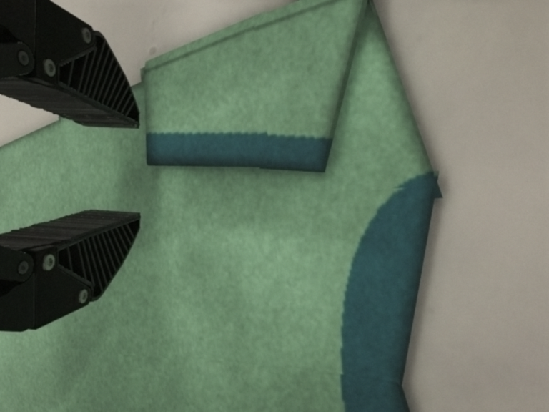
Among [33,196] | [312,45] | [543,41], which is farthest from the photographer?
[33,196]

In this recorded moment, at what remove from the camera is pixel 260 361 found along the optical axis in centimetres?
19.0

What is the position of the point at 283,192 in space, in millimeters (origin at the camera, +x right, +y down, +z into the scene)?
(4, -6, 181)

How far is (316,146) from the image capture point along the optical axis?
0.167 m

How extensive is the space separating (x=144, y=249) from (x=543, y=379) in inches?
7.43

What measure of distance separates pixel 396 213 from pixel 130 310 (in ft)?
0.523

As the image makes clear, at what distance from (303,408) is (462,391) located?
6.7 centimetres

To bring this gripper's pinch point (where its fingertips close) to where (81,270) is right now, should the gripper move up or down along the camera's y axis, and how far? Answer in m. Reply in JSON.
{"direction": "down", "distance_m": 0.040}

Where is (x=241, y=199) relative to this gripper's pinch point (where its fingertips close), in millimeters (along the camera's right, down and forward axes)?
(60, 14, 0)

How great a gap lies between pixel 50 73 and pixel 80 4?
0.160 metres

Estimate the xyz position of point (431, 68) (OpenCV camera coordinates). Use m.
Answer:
(0.060, -0.052, 0.154)

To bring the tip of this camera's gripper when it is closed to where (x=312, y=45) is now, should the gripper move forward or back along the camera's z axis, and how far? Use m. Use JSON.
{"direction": "back", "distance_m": 0.025}

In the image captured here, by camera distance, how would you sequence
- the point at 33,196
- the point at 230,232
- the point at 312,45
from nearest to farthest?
the point at 312,45 → the point at 230,232 → the point at 33,196

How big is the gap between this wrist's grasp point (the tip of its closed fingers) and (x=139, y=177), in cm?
3.1

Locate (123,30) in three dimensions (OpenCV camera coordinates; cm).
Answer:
(-8.7, -10.1, 23.1)

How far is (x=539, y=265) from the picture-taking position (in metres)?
0.140

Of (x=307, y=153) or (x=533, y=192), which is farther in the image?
(x=307, y=153)

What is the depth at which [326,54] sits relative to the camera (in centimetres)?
16.4

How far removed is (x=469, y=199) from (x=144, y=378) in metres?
0.192

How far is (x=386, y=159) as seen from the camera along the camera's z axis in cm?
15.8

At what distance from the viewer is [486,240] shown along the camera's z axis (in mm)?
147

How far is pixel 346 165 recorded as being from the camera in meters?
0.166

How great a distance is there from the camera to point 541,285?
0.458 ft

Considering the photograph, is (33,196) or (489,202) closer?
(489,202)

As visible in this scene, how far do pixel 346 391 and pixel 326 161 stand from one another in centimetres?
9.7

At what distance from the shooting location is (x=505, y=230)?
0.144 meters

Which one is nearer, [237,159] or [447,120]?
[447,120]
